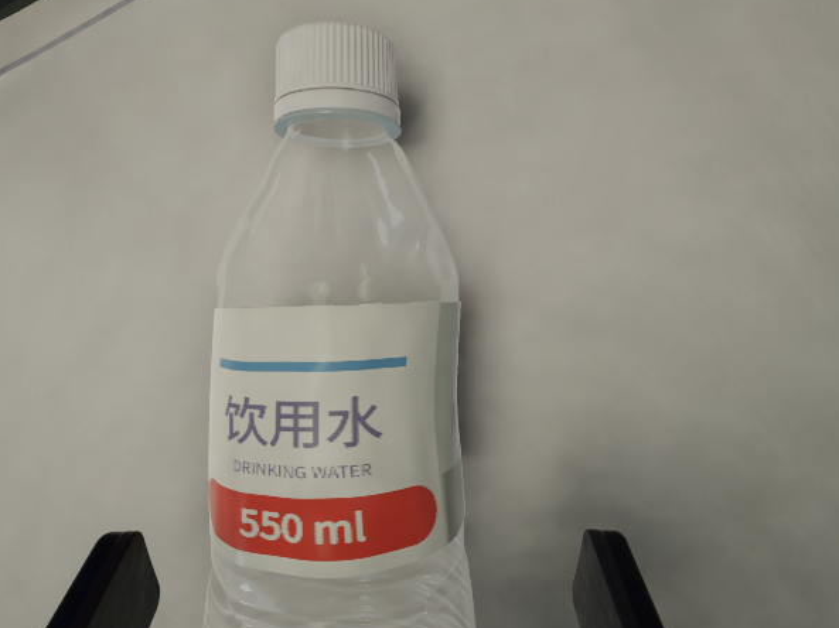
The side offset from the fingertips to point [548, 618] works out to six centimetres right.
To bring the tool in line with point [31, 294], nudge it left.
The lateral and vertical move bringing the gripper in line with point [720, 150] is eleven centimetres right and six centimetres up.
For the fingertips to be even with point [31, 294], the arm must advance six centimetres.
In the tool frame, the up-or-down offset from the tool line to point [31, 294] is two centimetres up.
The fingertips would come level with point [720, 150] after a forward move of eight centimetres.
